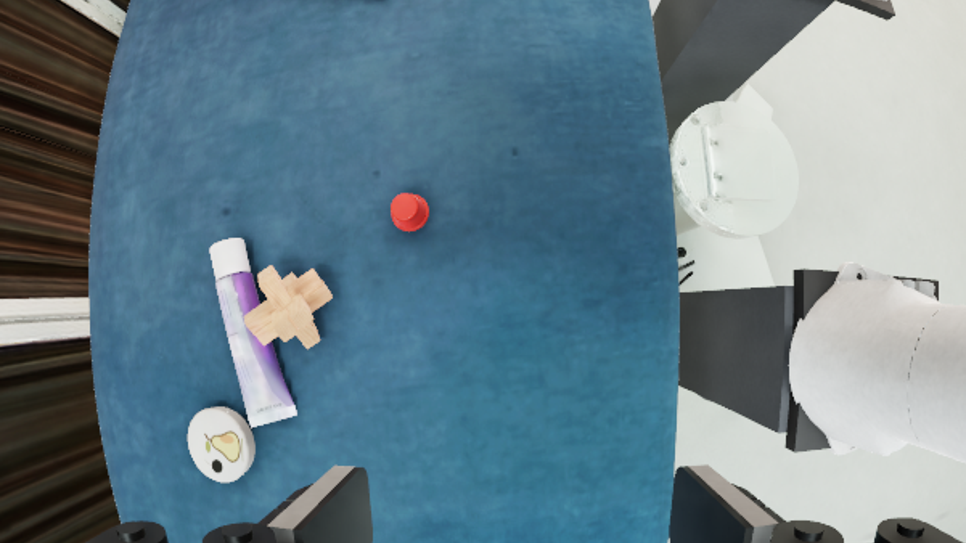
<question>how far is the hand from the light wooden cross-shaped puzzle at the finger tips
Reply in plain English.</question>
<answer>Distance from the fingertips to the light wooden cross-shaped puzzle: 29.2 cm.</answer>
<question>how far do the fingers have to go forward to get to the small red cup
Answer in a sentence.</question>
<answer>In the gripper's forward direction, the gap from the tips to the small red cup measures 26.5 cm.</answer>
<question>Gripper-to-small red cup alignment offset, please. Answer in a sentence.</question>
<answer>Aligning the claw with the small red cup in the gripper's own frame takes 8.8 cm to the left and 12.3 cm up.</answer>
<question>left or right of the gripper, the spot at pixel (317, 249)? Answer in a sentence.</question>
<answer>Horizontally, the spot at pixel (317, 249) is offset from the gripper to the left.</answer>
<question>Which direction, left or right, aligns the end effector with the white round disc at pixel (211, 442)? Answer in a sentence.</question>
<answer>With respect to the fingers, the white round disc is located on the left.</answer>
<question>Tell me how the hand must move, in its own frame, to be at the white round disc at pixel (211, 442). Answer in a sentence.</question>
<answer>In the end effector's own frame, reaching the white round disc at pixel (211, 442) takes a move of 28.3 cm to the left, 7.4 cm down and 26.9 cm forward.</answer>
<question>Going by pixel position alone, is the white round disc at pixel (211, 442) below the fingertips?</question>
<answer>No.</answer>
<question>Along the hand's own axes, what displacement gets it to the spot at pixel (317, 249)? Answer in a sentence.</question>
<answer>In the end effector's own frame, reaching the spot at pixel (317, 249) takes a move of 17.2 cm to the left, 9.8 cm up and 29.0 cm forward.</answer>
